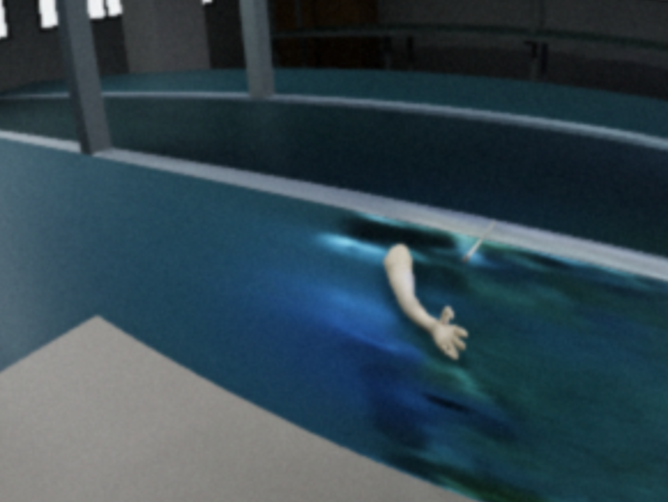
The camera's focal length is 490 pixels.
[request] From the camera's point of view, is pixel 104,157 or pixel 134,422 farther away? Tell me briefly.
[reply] Pixel 104,157, by depth.
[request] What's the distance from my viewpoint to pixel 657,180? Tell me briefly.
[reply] That's 489mm.
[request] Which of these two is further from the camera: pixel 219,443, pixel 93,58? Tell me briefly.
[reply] Pixel 93,58, I'd say.
